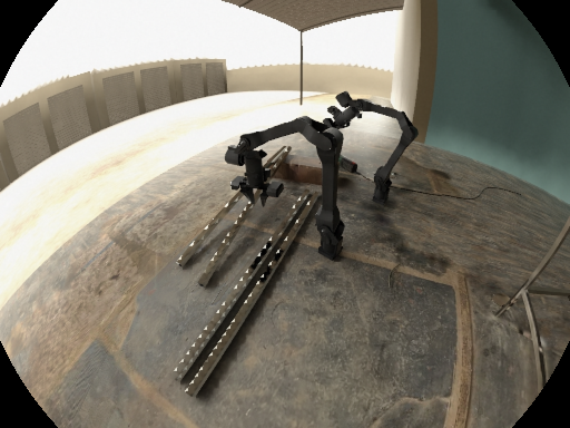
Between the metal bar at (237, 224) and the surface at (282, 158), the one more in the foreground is the metal bar at (237, 224).
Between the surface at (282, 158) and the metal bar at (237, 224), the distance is 51 centimeters.
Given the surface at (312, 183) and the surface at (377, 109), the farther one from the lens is the surface at (312, 183).
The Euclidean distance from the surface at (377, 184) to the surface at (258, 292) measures 71 centimeters.
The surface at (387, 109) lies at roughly 75 centimeters from the camera.
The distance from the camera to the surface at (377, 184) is 92 centimeters.
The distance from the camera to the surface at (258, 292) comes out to 58 centimeters.
